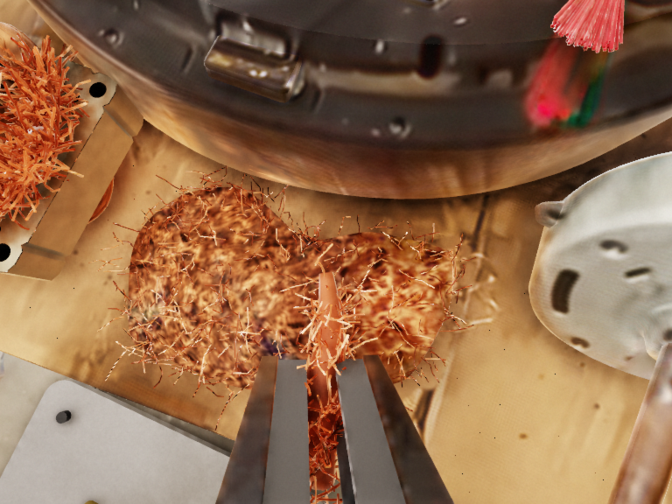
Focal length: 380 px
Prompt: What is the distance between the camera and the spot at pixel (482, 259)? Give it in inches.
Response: 6.4 inches

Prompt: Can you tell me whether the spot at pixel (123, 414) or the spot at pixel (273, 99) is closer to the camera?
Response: The spot at pixel (273, 99)

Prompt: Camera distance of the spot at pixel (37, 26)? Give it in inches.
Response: 6.7 inches

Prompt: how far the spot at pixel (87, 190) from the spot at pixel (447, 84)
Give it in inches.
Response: 5.0 inches

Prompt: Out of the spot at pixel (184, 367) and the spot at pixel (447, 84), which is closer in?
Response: The spot at pixel (447, 84)

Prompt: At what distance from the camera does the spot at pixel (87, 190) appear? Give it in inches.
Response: 5.2 inches

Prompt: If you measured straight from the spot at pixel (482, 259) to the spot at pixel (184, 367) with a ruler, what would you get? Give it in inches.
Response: 5.1 inches

